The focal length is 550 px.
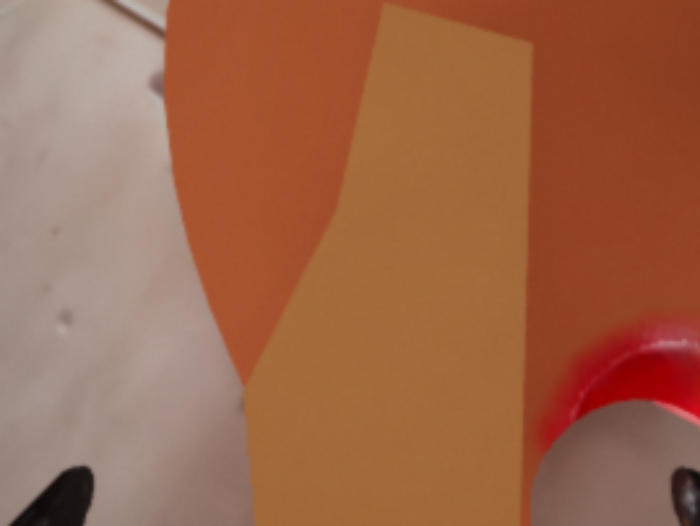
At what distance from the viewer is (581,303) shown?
166 mm

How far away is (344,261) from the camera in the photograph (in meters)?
0.124

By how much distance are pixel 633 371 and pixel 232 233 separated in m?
0.130

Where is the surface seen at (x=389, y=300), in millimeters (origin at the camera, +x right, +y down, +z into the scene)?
(9, 8, 123)

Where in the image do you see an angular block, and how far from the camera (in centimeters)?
(425,506), 12.2 centimeters

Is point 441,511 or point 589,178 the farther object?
point 589,178

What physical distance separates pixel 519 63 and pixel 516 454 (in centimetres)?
8.7

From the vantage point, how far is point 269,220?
17.3 cm

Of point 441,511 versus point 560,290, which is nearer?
point 441,511

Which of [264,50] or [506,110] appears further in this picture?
[264,50]

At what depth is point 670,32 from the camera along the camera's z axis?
16.5cm

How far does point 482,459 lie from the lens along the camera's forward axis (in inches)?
4.78

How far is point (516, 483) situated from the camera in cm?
12.1

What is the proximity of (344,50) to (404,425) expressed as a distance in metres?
0.115

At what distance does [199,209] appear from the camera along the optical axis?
0.573 ft

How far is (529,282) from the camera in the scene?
0.167 m

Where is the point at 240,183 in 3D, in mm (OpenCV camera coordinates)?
(-33, -25, 174)

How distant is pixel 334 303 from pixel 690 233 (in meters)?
0.117
